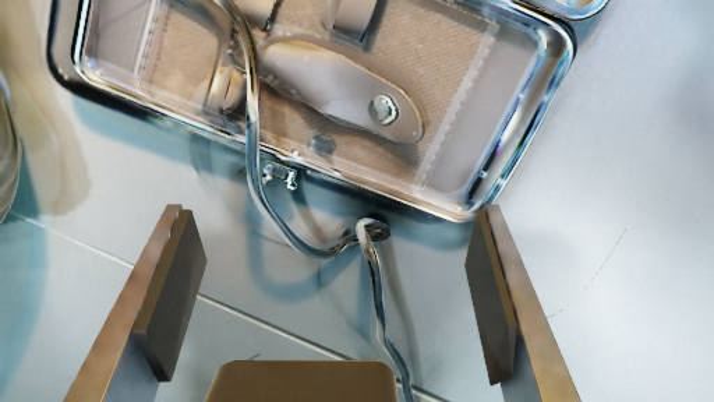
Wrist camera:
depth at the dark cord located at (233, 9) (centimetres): 16
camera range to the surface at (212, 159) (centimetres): 20
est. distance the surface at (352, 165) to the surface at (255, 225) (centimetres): 5
